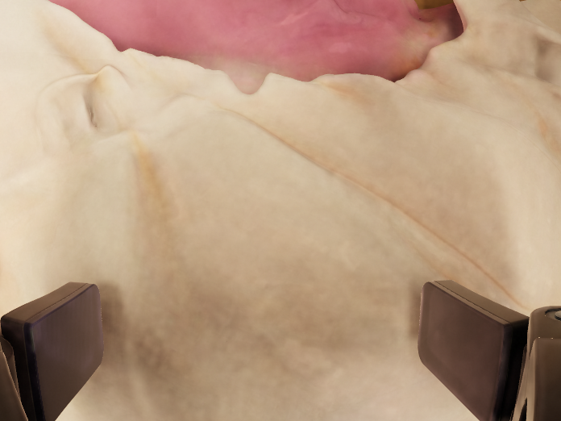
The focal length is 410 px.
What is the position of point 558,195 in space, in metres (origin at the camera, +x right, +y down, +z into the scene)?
(0.099, -0.003, 0.122)

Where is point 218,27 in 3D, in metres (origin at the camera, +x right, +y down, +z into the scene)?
(-0.021, -0.063, 0.131)

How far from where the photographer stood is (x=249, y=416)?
96 millimetres

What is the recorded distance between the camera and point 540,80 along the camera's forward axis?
133mm

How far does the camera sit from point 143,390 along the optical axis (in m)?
0.098

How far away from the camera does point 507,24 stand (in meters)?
0.135

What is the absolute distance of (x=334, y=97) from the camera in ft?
0.418

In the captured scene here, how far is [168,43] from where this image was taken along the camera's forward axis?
137 mm

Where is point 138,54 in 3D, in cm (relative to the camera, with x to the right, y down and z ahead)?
(-5.0, -5.5, 13.2)

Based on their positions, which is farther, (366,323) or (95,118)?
(95,118)

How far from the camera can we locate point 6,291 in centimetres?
12.7

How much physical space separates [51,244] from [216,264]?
0.056 meters

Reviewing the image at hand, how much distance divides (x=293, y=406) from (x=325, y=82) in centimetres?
10.0

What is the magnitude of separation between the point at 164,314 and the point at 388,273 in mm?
61

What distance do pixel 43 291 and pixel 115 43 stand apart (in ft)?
0.316

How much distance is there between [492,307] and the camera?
73mm

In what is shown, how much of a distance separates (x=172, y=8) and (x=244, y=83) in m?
0.040

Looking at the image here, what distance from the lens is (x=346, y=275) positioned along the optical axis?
0.109 meters

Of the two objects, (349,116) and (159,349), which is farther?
(349,116)

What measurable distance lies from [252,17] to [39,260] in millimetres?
111

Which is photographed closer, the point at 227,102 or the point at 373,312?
the point at 373,312
